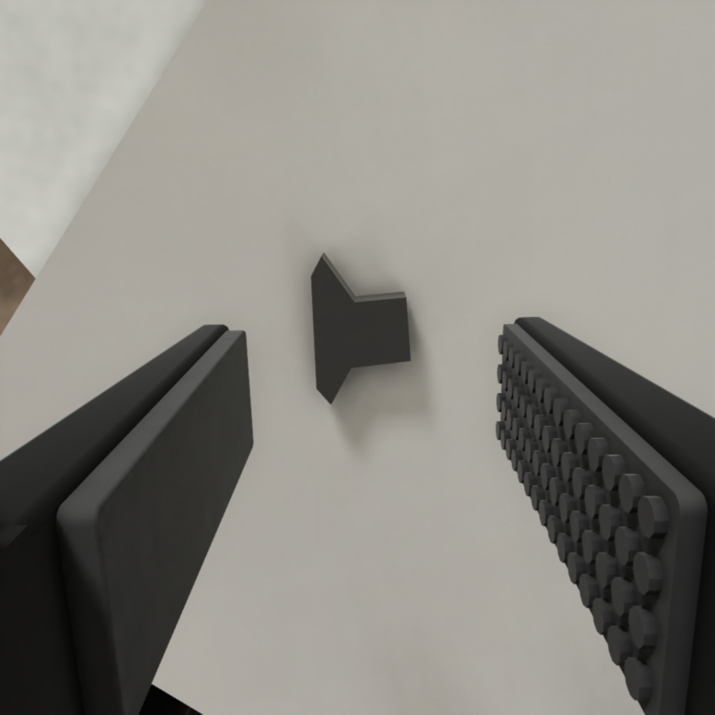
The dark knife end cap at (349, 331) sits 153 millimeters from the camera.
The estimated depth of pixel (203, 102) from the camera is 150 millimeters.
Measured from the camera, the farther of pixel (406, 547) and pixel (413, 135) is pixel (406, 547).
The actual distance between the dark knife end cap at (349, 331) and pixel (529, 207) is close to 51 millimeters.
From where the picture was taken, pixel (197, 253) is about 159 millimeters away.
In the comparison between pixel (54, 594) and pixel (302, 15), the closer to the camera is pixel (54, 594).
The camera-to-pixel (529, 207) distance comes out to 155 millimeters.
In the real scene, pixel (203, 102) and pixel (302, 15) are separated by 29 millimeters, point to point.
